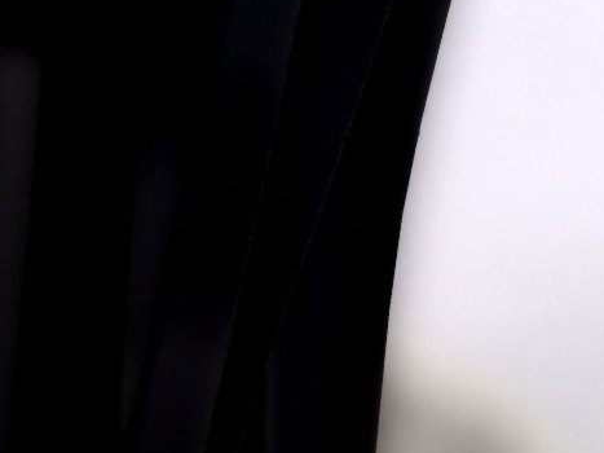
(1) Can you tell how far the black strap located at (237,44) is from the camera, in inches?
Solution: Roughly 8.3 in
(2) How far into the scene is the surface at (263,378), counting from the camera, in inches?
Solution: Roughly 8.7 in
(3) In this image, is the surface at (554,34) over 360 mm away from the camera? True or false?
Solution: False
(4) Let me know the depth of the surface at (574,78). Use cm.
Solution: Roughly 22.8 cm
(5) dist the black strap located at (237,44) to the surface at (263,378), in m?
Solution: Roughly 0.075 m
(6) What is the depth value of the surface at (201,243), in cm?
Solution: Roughly 21.1 cm
